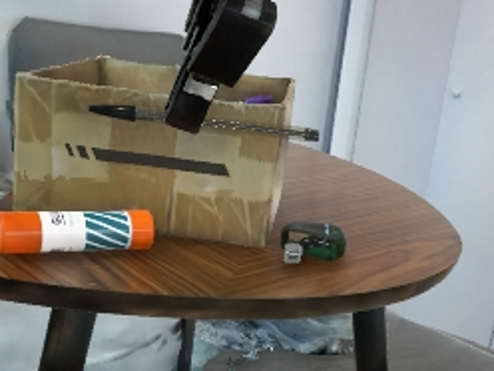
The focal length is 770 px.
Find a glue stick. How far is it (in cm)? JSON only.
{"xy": [70, 228], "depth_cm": 51.3}
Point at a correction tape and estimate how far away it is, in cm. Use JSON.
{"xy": [299, 242], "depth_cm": 56.7}
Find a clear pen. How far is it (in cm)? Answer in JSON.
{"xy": [281, 132], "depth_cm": 48.0}
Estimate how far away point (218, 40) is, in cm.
39.3
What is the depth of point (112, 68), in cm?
77.5
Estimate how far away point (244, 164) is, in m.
0.56
